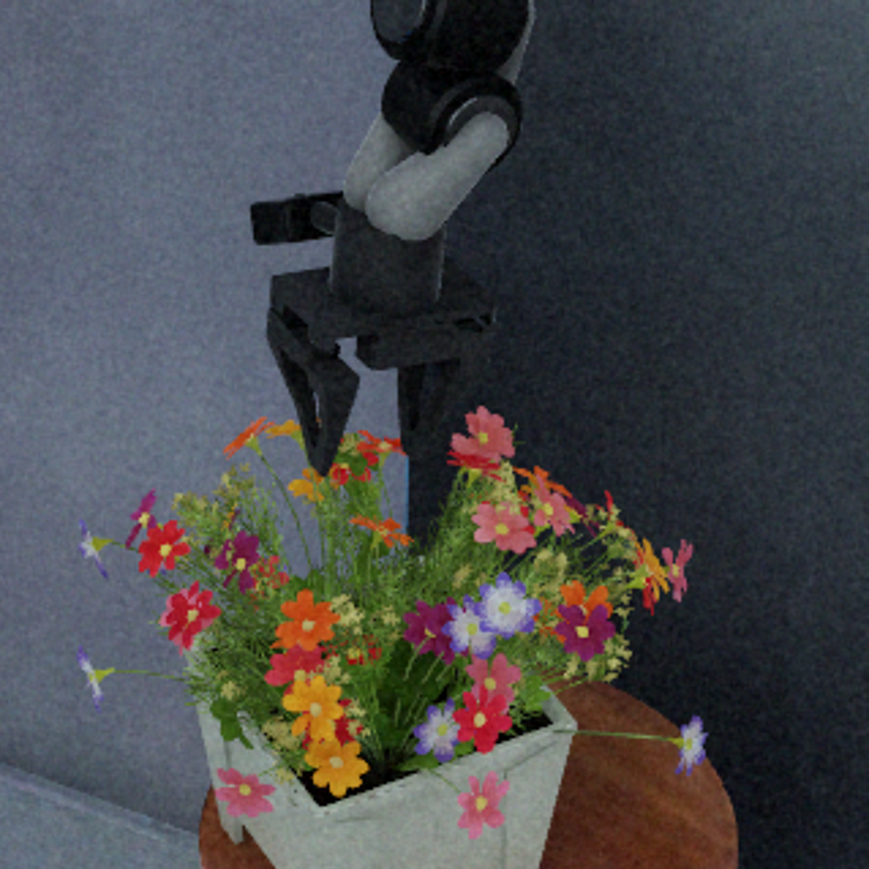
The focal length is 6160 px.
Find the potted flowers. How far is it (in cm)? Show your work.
Pixel: (393, 799)
Endpoints: (210, 776), (579, 501)
Span in pixels = sqrt((579 - 210)^2 + (776 - 501)^2) = 460 px
Actual span ≈ 25.5 cm
Depth = focal length * actual span / span in pixels = 6160 * 25.5 / 460 = 341.5 cm
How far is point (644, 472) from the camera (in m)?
3.522
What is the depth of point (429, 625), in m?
3.194
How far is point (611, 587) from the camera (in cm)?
329.9
